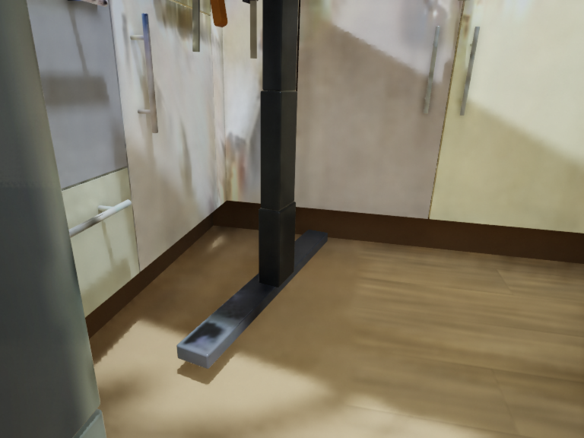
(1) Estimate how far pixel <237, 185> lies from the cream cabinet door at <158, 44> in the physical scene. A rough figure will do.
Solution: About 0.53 metres apart.
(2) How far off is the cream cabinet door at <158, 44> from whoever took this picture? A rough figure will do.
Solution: Its depth is about 0.78 metres.
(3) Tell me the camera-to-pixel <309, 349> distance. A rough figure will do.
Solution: Somewhere near 0.78 metres.
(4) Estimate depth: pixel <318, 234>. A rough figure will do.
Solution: It's about 1.18 metres away.
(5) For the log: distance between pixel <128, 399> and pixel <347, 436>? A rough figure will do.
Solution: About 0.36 metres, straight-line.
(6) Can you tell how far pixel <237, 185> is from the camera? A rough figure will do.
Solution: Roughly 1.23 metres from the viewpoint.
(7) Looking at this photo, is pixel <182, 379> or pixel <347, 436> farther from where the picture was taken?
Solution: Pixel <182, 379> is deeper.
